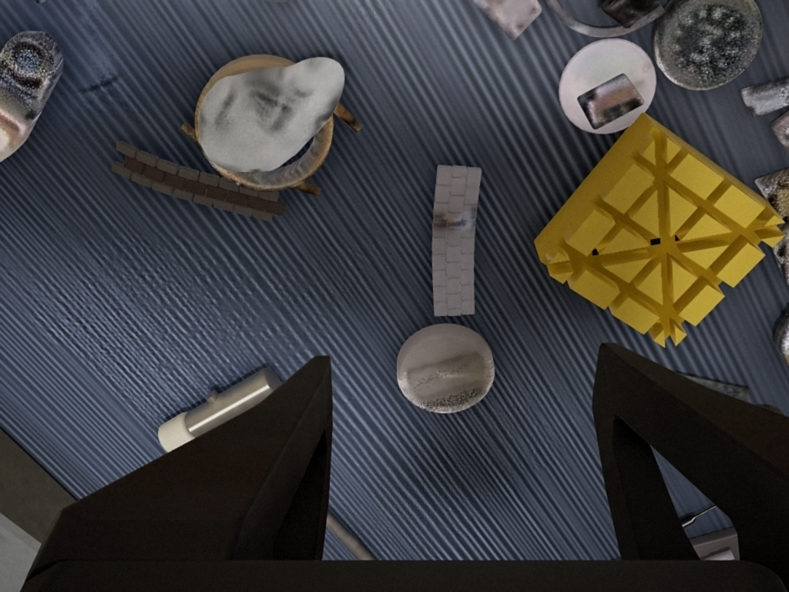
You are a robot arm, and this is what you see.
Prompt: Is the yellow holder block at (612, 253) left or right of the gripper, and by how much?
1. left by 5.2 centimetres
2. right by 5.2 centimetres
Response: 2.

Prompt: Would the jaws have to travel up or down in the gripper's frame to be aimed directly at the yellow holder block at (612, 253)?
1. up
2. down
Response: 2.

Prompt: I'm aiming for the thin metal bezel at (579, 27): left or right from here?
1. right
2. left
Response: 1.

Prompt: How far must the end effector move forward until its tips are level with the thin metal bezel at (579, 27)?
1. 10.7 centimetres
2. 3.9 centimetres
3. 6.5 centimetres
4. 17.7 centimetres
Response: 1.

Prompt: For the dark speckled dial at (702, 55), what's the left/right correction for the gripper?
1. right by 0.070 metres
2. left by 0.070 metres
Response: 1.

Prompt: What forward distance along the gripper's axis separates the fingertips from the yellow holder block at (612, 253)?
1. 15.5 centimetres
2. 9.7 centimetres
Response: 2.

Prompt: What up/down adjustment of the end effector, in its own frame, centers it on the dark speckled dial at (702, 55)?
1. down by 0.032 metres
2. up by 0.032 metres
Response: 2.

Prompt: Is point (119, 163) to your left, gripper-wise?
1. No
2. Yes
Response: 2.

